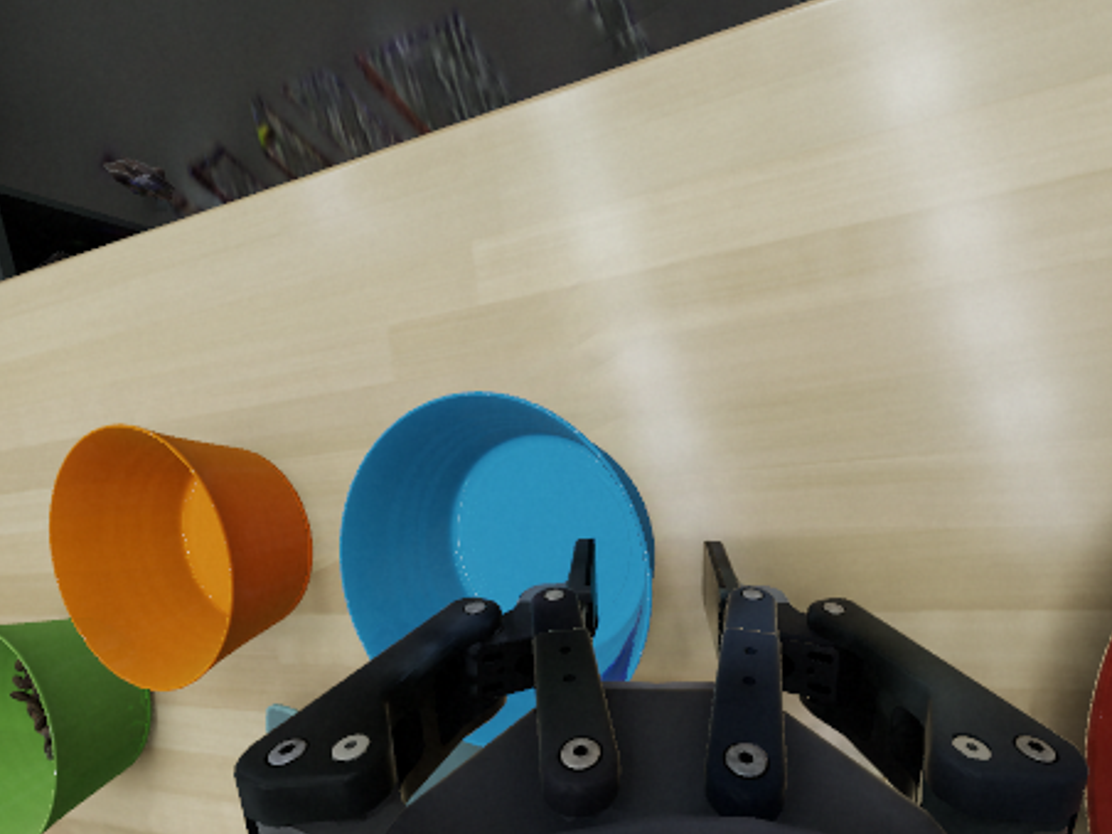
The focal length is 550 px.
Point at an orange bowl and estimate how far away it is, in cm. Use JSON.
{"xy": [168, 515], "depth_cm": 28.7}
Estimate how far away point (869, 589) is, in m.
0.189
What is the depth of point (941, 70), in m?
0.172
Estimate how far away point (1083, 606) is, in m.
0.170
